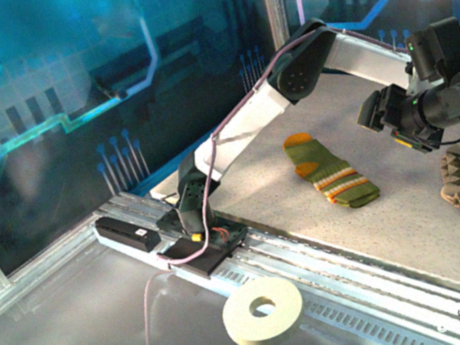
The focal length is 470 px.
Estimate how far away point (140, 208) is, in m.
1.063
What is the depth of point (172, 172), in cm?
126.9
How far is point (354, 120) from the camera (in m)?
1.207
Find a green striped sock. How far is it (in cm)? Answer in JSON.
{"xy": [374, 196], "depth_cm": 90.6}
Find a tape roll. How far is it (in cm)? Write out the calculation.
Pixel: (283, 316)
Endpoints: (223, 311), (304, 311)
Size in the image = 304 - 223 = 81 px
True size: about 12.5 cm
Distance from the camera = focal length * true size / size in the image = 470 * 12.5 / 81 = 72.5 cm
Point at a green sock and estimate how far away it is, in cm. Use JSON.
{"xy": [313, 154], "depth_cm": 107.4}
